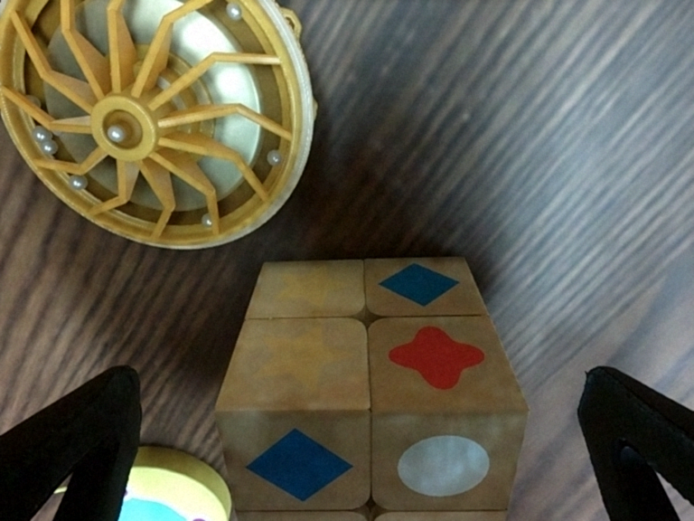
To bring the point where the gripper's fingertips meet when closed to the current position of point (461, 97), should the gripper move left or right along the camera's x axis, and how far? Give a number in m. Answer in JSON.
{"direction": "right", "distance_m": 0.020}

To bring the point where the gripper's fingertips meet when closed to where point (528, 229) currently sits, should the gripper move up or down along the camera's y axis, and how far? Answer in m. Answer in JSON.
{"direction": "up", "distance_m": 0.035}

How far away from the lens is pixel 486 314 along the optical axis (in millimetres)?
95

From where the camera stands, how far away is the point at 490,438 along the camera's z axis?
76 mm

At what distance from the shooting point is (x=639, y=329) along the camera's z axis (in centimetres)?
12.6

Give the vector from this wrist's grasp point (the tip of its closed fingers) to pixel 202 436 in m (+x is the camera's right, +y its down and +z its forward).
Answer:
(-0.048, 0.027, 0.048)

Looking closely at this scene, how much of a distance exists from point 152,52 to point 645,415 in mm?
95

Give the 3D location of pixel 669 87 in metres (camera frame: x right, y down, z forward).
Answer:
(0.066, -0.035, 0.097)

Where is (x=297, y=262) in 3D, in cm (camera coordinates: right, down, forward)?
(-1.2, 0.1, 11.6)

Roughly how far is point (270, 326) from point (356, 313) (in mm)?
17

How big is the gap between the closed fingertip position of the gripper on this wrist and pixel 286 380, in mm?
25

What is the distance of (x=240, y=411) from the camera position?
0.074 metres

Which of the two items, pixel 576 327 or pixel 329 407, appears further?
pixel 576 327

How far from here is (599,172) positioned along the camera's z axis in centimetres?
10.6

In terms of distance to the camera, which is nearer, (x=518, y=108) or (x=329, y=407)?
(x=329, y=407)

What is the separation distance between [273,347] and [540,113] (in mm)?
73

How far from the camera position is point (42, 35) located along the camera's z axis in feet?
0.245

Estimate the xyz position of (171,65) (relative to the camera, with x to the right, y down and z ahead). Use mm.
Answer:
(-27, -30, 73)

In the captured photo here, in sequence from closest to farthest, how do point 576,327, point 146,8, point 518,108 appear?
1. point 146,8
2. point 518,108
3. point 576,327

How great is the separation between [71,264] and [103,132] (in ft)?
0.213

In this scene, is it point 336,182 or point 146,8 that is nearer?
point 146,8

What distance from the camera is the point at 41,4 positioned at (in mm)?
71

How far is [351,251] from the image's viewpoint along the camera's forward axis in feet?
0.381

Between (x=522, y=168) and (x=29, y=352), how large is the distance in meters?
0.138

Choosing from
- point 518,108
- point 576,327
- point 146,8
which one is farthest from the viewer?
point 576,327

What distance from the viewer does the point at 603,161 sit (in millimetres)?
105

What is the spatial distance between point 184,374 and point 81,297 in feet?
0.112
